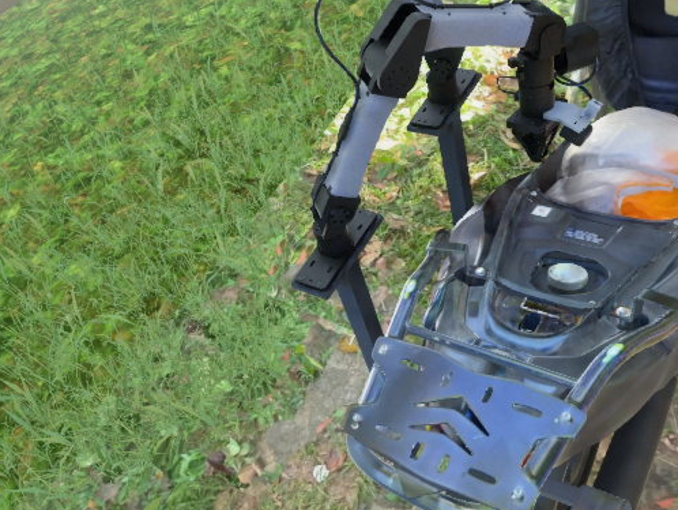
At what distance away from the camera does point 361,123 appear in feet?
3.500

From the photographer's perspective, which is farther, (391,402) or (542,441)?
(391,402)

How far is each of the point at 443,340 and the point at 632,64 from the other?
3.008ft

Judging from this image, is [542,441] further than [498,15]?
No

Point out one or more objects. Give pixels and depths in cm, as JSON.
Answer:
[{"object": "black plastic panel", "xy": [553, 231], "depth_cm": 122.4}, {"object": "silver fuel cap", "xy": [561, 277], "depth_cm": 111.5}]

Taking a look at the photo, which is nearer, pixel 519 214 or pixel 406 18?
pixel 406 18

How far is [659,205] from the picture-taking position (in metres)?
1.311

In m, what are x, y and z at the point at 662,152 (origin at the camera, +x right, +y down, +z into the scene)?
(0.617, -0.197, 1.327)

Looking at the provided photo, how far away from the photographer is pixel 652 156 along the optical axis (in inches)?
52.03

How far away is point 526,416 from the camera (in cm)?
81.7

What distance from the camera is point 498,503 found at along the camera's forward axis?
759mm

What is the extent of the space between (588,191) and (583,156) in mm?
87

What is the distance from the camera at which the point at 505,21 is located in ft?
3.359

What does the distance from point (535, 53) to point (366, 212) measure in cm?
41.2

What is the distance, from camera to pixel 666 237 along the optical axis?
1.175m

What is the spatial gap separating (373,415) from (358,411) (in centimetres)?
2.1

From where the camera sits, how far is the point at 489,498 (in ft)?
2.512

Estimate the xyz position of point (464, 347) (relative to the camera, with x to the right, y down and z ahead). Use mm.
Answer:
(167, 122, 910)
